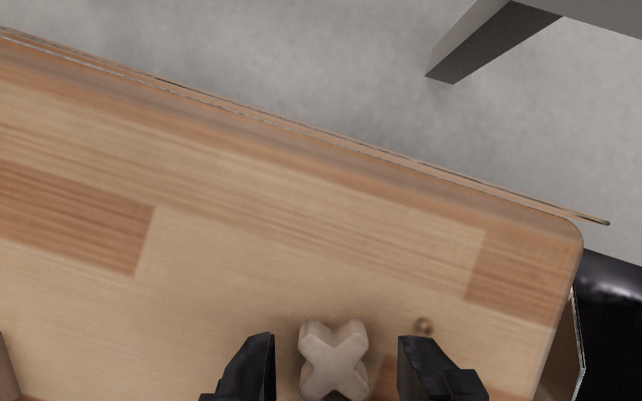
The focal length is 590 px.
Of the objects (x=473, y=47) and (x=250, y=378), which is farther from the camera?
(x=473, y=47)

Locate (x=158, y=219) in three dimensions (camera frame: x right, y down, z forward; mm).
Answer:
(-64, 7, 232)

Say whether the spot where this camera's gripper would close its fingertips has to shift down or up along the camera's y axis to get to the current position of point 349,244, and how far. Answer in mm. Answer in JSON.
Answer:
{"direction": "up", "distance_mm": 39}

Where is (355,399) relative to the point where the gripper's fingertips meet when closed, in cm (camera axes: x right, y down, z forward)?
(0.5, 1.5, 0.1)

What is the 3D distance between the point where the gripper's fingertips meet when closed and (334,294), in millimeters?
30

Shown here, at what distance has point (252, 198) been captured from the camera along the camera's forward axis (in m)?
0.231

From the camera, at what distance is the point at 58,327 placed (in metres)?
0.235

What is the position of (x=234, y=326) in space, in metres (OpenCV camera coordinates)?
(-0.035, 0.050, 0.234)

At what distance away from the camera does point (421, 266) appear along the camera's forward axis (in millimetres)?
232

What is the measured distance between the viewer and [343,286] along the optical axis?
23.3cm

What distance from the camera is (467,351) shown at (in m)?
0.234

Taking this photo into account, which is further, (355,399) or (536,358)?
(536,358)

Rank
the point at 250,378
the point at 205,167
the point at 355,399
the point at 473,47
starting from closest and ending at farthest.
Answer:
the point at 250,378 < the point at 355,399 < the point at 205,167 < the point at 473,47

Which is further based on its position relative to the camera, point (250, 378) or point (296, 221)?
point (296, 221)

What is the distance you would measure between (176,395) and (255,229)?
74mm

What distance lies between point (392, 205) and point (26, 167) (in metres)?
0.145

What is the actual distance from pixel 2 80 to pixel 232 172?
0.097m

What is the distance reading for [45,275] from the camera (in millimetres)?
233

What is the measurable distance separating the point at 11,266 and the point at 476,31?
41.8cm

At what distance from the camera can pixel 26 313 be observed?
0.234 m

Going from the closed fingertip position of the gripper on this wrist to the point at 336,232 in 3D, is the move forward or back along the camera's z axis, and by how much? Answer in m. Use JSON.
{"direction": "forward", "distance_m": 0.022}

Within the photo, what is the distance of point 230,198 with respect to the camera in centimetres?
23.1

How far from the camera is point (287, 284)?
23.3 centimetres

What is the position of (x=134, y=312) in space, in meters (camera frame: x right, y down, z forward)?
(-0.075, 0.045, 0.234)

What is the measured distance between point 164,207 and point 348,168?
0.074 m

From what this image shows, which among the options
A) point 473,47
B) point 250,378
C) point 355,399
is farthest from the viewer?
point 473,47
